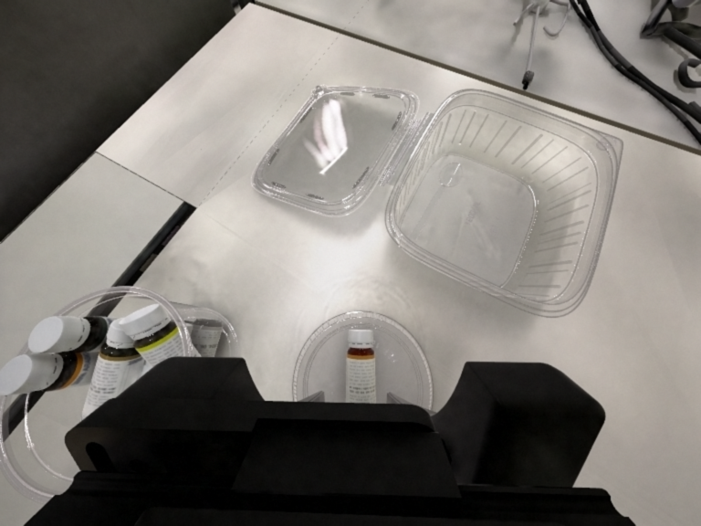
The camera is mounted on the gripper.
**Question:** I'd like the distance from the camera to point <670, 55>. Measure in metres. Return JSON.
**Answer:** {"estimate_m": 0.276}

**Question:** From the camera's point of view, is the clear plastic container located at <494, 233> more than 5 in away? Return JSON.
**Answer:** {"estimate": true}

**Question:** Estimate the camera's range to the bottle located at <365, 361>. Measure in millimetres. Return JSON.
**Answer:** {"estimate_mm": 163}

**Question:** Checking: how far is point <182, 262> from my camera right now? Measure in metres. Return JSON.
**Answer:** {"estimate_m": 0.219}

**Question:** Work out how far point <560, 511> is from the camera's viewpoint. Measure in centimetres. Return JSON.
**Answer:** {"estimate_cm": 2.8}

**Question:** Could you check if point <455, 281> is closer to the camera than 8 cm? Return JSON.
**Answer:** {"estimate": false}

